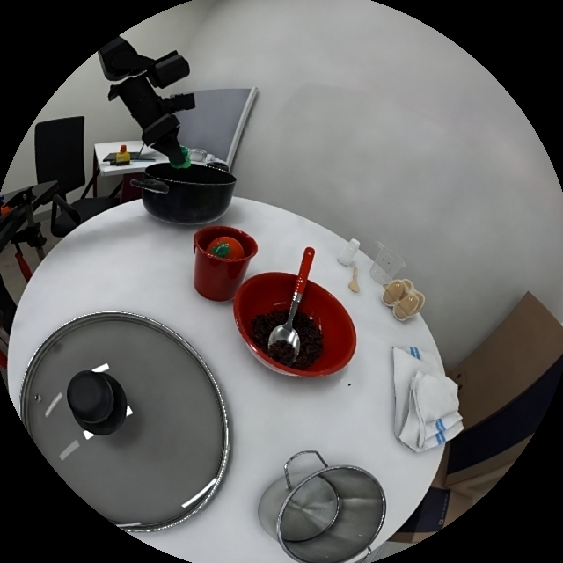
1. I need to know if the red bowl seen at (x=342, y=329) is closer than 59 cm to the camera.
Yes.
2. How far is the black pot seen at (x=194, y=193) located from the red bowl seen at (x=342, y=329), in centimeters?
~37.1 cm.
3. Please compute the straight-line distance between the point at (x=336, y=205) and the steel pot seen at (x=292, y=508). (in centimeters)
~96.5 cm.
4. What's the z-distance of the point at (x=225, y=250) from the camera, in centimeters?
~27.3 cm.
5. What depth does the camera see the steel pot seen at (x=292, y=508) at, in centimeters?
~10.6 cm.
